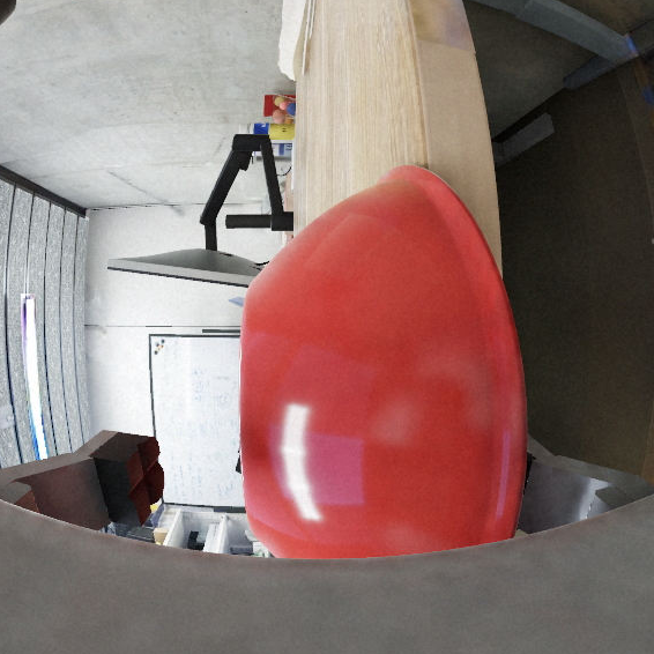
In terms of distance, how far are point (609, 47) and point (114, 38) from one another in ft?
4.375

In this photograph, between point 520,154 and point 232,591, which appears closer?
point 232,591

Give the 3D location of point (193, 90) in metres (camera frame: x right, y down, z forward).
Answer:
(-0.460, -0.809, 1.052)

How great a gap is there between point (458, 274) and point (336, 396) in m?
0.032

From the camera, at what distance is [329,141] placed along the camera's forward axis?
0.876 ft

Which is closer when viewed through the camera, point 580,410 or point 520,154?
point 580,410

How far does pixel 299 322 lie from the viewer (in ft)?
0.265

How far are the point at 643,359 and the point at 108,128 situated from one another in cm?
203.6

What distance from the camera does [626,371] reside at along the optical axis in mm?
785

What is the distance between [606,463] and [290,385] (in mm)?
1176

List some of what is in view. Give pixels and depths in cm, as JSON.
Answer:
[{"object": "off-white cloth", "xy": [295, 64], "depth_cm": 44.0}, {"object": "red dish", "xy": [364, 418], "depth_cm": 6.6}]

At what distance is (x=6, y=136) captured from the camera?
3.495ft

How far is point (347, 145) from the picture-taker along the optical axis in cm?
20.1

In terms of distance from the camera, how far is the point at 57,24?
1.859 ft

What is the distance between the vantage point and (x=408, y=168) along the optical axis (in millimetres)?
100

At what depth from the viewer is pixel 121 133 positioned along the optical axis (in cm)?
129.6

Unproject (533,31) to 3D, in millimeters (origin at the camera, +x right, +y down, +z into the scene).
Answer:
(555, -771, 665)

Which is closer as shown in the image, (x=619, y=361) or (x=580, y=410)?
(x=619, y=361)
